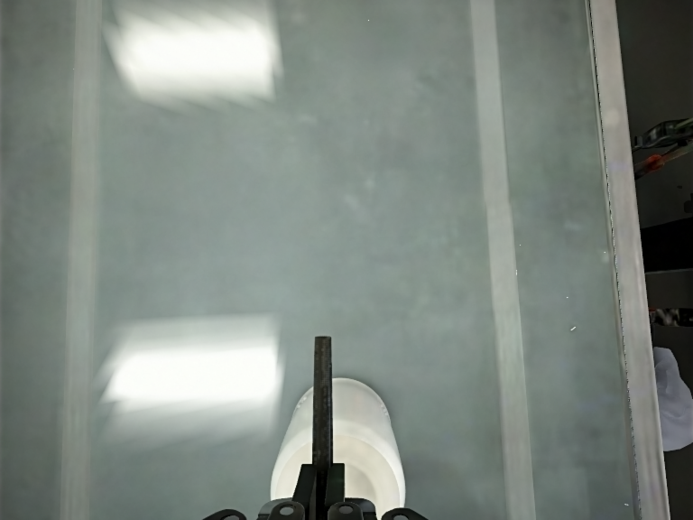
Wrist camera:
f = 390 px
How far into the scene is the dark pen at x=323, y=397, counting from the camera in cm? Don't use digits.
seventeen centimetres
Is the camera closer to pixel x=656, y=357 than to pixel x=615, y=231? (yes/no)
no
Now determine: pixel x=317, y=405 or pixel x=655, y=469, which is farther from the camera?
pixel x=655, y=469
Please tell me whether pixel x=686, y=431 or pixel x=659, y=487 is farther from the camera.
pixel x=686, y=431
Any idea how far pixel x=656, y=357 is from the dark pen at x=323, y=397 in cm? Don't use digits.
one hundred fifty-five centimetres
